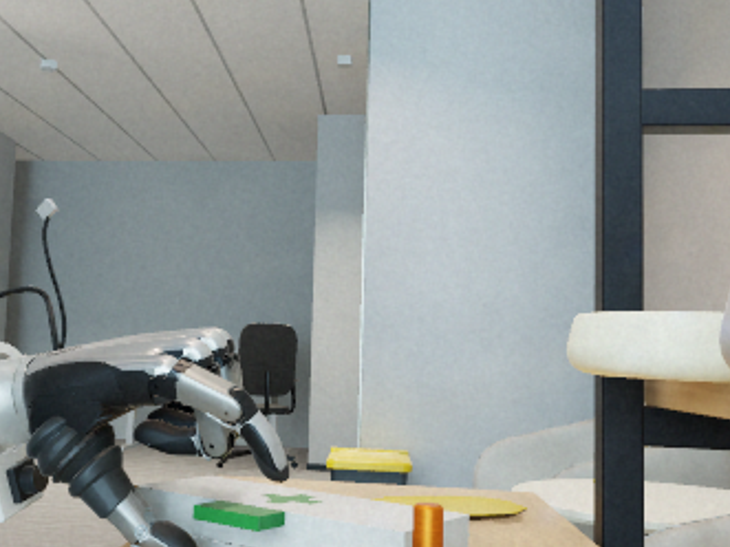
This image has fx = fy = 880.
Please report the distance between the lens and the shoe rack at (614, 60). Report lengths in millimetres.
approx. 533mm
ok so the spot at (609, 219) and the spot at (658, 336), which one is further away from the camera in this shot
the spot at (609, 219)
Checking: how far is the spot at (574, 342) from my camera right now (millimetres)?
approx. 433mm
